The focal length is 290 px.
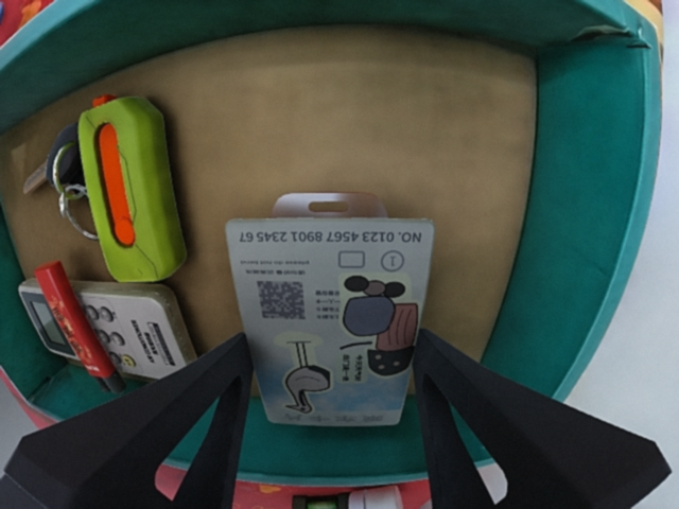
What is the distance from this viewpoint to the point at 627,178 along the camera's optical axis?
0.176 ft

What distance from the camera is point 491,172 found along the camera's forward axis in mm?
99

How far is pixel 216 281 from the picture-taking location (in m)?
0.12

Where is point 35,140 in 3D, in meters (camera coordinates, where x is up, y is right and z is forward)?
(0.059, -0.158, 0.084)

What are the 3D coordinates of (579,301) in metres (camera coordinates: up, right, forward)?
(-0.016, 0.082, 0.075)

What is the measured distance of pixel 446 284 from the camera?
0.393ft

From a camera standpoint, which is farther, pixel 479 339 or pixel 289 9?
pixel 479 339

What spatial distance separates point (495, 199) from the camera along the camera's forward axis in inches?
4.09

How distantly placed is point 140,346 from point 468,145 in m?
0.17

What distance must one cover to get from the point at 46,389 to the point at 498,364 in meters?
0.29

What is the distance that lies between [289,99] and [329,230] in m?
0.05

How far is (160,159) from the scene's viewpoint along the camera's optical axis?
0.09 meters

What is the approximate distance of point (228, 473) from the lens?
0.206ft

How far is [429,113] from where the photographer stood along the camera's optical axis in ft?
0.30

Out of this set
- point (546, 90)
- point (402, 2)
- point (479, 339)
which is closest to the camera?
point (402, 2)

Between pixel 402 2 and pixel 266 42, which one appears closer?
pixel 402 2

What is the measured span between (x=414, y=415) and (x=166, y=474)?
0.31 metres
